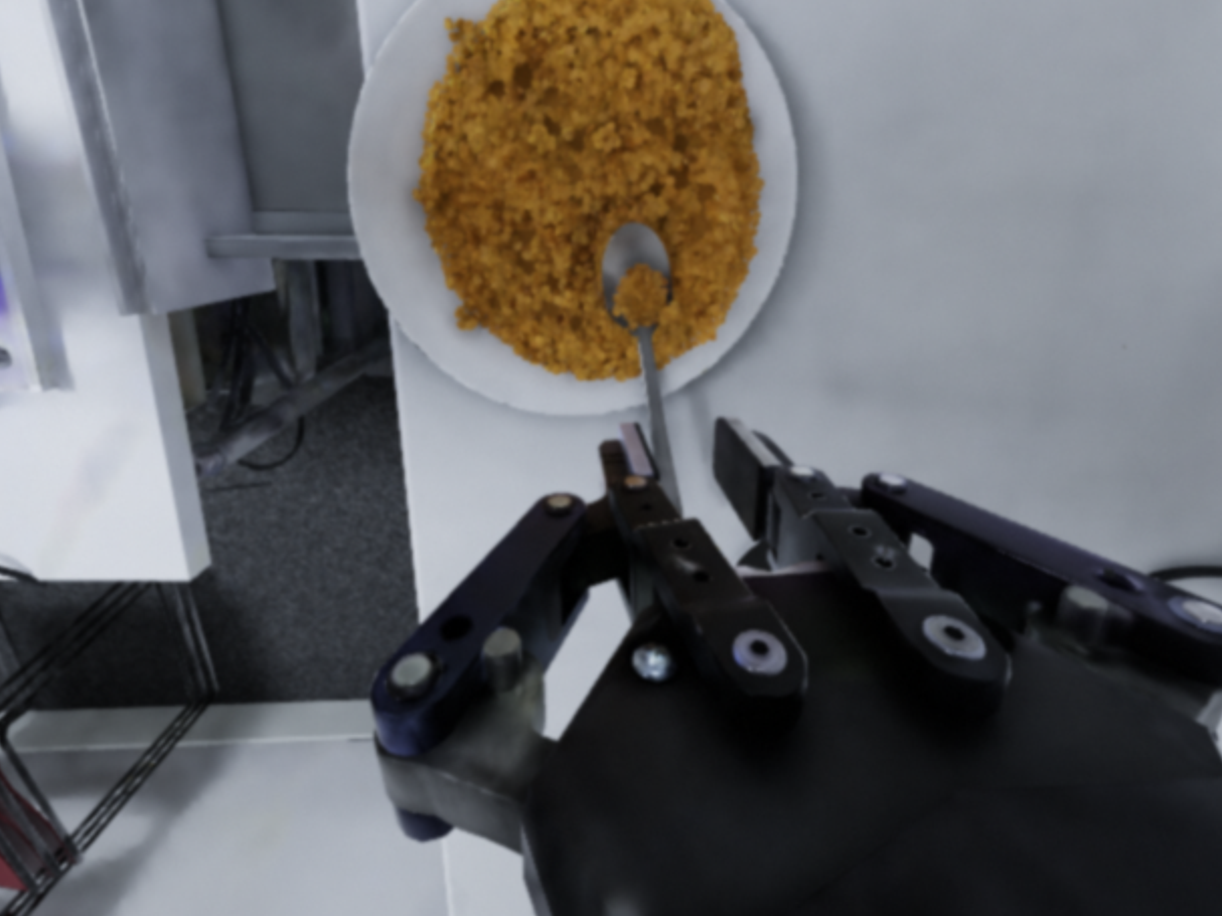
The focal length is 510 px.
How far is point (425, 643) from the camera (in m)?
0.08
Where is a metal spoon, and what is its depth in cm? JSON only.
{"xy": [651, 252], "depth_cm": 22.7}
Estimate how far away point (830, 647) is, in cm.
7.6
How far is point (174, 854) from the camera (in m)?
1.09
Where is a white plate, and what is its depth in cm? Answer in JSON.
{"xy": [415, 131], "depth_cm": 21.4}
